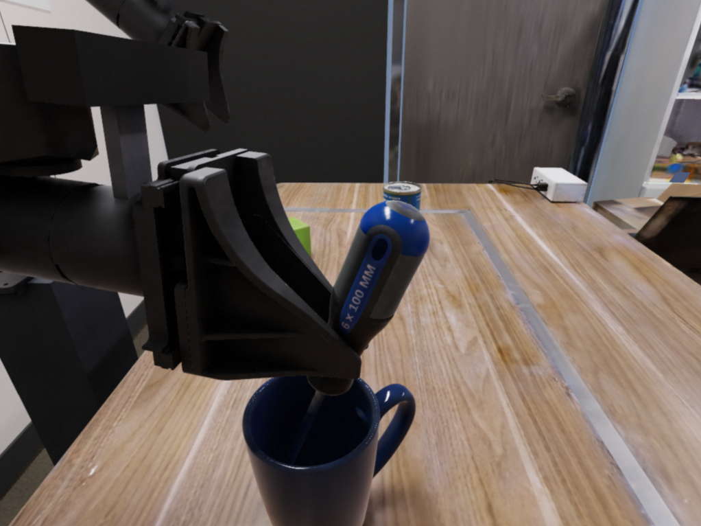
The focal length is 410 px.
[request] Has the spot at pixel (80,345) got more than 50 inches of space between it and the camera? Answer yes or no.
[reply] No
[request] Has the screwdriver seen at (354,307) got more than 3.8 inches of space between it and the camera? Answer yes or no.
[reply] Yes
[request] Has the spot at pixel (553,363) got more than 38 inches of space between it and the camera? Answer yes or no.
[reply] No
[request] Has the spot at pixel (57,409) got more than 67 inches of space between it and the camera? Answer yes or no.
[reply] No
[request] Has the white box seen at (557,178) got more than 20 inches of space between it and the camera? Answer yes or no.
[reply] Yes
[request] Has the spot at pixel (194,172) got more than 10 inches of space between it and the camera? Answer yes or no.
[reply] No
